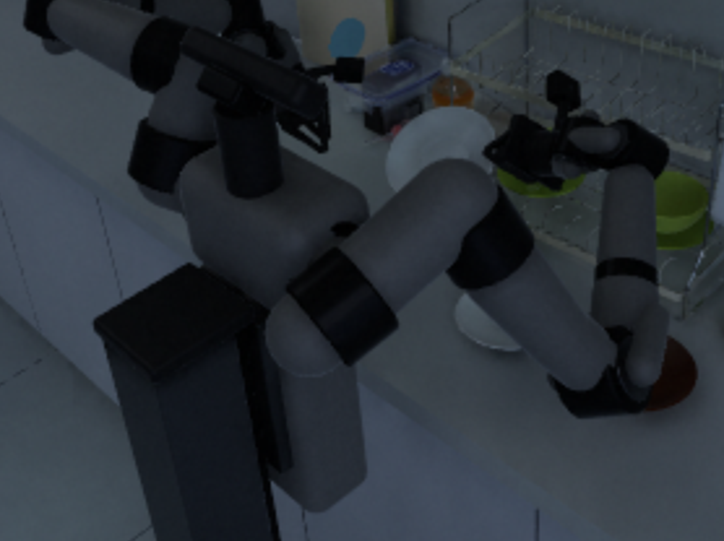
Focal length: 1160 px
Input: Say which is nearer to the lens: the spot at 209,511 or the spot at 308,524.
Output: The spot at 209,511.
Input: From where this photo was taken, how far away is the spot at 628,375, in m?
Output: 1.20 m.
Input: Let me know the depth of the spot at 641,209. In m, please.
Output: 1.32 m.
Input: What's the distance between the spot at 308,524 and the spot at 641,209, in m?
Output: 1.02 m.
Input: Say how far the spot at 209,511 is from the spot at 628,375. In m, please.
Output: 0.45 m.
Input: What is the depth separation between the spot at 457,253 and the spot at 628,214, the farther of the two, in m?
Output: 0.24 m.
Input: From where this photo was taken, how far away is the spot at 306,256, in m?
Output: 1.10 m.
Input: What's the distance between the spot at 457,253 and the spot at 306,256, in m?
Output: 0.14 m.
